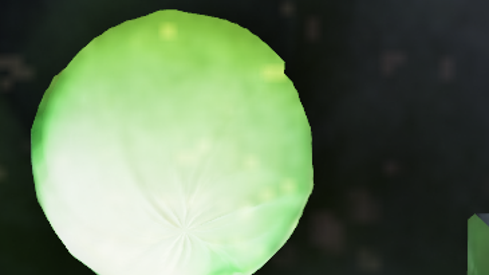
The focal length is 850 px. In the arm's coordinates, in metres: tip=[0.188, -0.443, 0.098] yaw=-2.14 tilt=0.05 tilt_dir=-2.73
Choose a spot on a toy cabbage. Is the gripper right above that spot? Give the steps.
Toy cabbage: pixel (223, 169)
Spot straight below the gripper: (206, 199)
Gap right in the picture ≈ 0.003 m
Gap up in the picture ≈ 0.005 m
Picture right, in the arm's axes = (cos(yaw), sin(yaw)) = (cos(-2.14), sin(-2.14)) = (-0.539, -0.842)
Picture up, in the arm's axes = (-sin(yaw), cos(yaw)) = (0.842, -0.539)
Move = gap right × picture right + gap up × picture up = 0.003 × (-0.539, -0.842) + 0.005 × (0.842, -0.539) = (0.003, -0.005) m
Goal = tip + move = (0.188, -0.443) + (0.003, -0.005) = (0.191, -0.448) m
Distance to move = √(0.003² + (-0.005)²) = 0.006 m
Lined up (within 0.02 m)? 0.006 < 0.02, so yes
